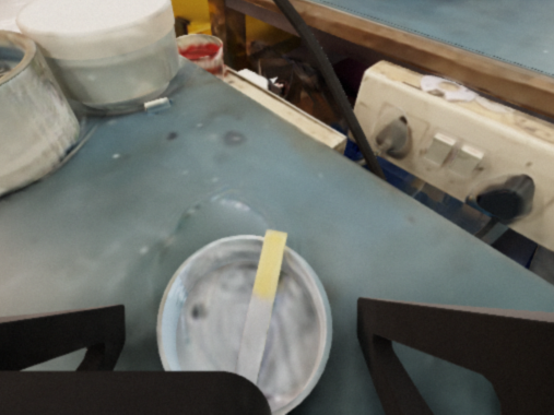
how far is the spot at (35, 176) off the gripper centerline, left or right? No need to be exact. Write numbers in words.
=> left: eleven centimetres
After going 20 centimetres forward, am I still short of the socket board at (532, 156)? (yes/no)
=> no
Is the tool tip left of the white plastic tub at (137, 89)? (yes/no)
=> no
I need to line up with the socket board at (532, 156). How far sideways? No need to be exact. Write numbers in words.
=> right: twenty-two centimetres
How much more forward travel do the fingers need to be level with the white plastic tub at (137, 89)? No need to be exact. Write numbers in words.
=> nine centimetres
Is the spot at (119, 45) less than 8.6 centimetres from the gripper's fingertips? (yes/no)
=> no
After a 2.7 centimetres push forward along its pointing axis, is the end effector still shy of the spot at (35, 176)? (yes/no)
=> yes
